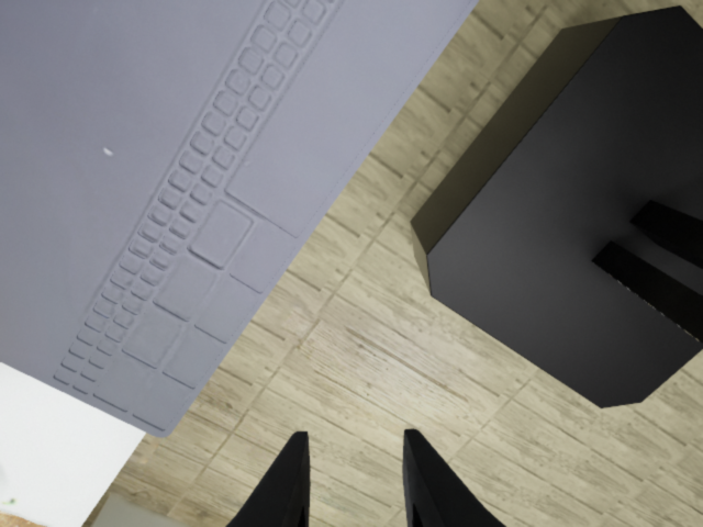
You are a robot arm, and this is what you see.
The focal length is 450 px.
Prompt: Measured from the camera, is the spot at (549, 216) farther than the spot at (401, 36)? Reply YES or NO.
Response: YES

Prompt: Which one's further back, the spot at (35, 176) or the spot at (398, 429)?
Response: the spot at (398, 429)

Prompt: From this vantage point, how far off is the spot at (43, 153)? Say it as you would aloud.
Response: eighteen centimetres

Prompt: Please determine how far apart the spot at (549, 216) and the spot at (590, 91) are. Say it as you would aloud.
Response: twenty-one centimetres

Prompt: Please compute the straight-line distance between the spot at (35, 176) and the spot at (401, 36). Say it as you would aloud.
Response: sixteen centimetres

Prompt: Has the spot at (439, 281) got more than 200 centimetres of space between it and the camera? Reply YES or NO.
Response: NO

